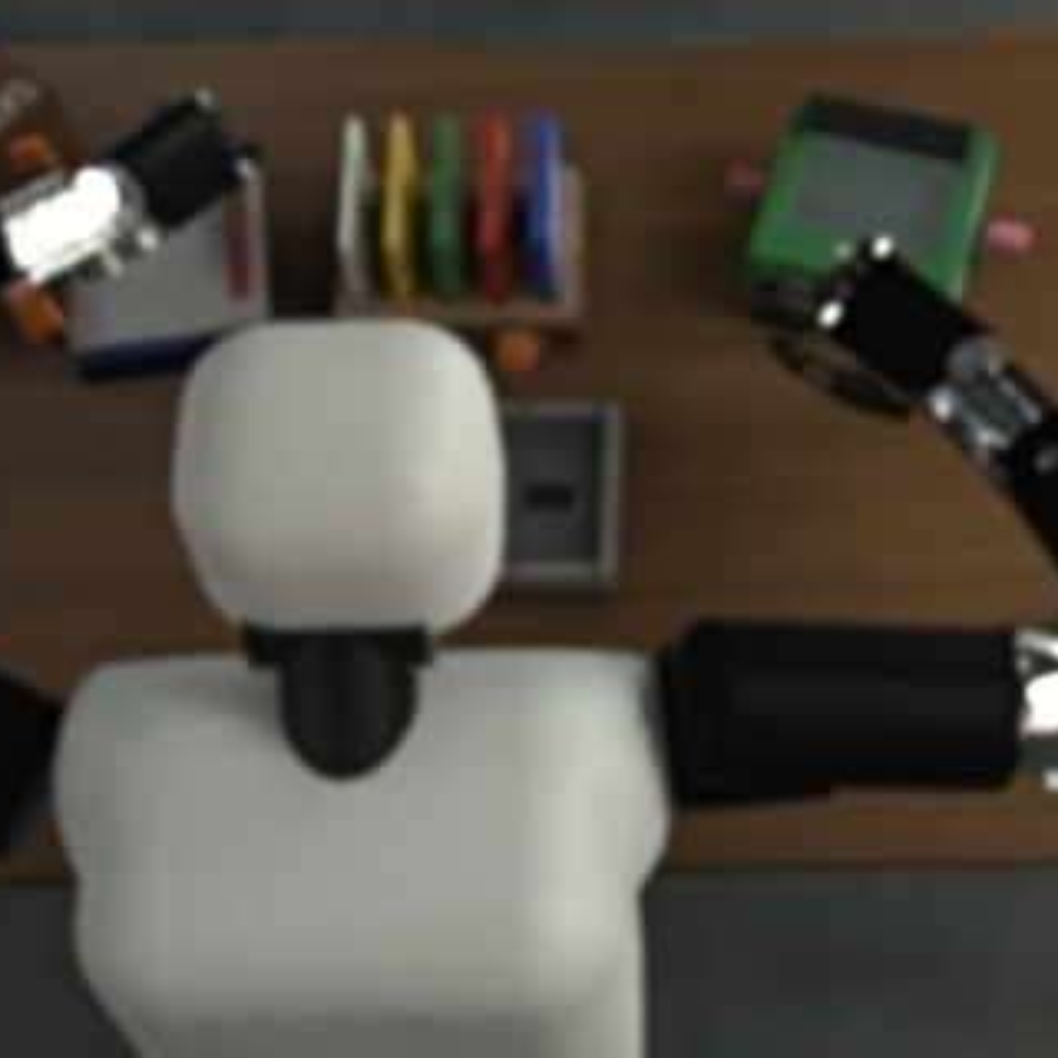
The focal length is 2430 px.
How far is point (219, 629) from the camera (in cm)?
167.7
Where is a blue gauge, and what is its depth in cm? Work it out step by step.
Location: (550, 279)
Edges: (545, 113), (545, 304)
Apparent span = 304 − 113 = 191 px
True span ≈ 13.8 cm
Depth = focal length × true span / apparent span = 2430 × 13.8 / 191 = 175.6 cm
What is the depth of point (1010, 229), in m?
1.772
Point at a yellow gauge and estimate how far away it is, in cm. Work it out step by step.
Location: (401, 170)
Edges: (396, 295), (405, 123)
Apparent span = √((405 − 396)² + (295 − 123)²) = 172 px
True span ≈ 12.7 cm
Depth = focal length × true span / apparent span = 2430 × 12.7 / 172 = 179.4 cm
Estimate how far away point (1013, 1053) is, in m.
2.235
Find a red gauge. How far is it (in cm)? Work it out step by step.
Location: (494, 180)
Edges: (493, 306), (498, 115)
Apparent span = √((498 − 493)² + (306 − 115)²) = 191 px
True span ≈ 13.8 cm
Depth = focal length × true span / apparent span = 2430 × 13.8 / 191 = 175.6 cm
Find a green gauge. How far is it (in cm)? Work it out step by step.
Location: (447, 170)
Edges: (447, 116), (447, 307)
Apparent span = 307 − 116 = 191 px
True span ≈ 13.8 cm
Depth = focal length × true span / apparent span = 2430 × 13.8 / 191 = 175.6 cm
